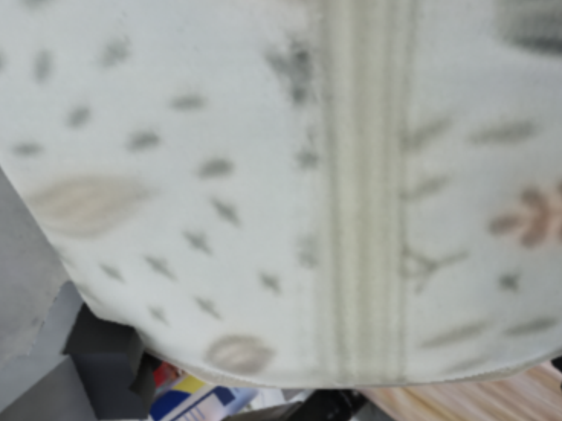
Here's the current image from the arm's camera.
Input: Tell me the distance from the camera to the spot at x=544, y=391. Reply in plain English.
Output: 29.9 cm or so.
Input: Please compute the straight-line distance between the spot at x=379, y=414 and the spot at x=298, y=221. Reply in plain English.
Output: It's about 56.9 cm.
Input: Compared to the spot at x=298, y=221, how much farther from the lens is the spot at x=379, y=414? Reply in plain English.
Output: My estimate is 52.0 cm.
Input: Guess how far the spot at x=72, y=272 is from the lens. Reply in plain English.
Output: 8.4 cm or so.
Input: Give the depth of the spot at x=118, y=199 relative to the camera. Reply in plain English.
Output: 7.2 cm.
Input: Are the camera and the spot at x=61, y=398 more than 12 cm apart? Write 1 for yes and 0 for no.
Output: 0
Input: How far does the spot at x=411, y=257 lie from the point of view of this shot? Reply in plain English.
Output: Maybe 7.0 cm.
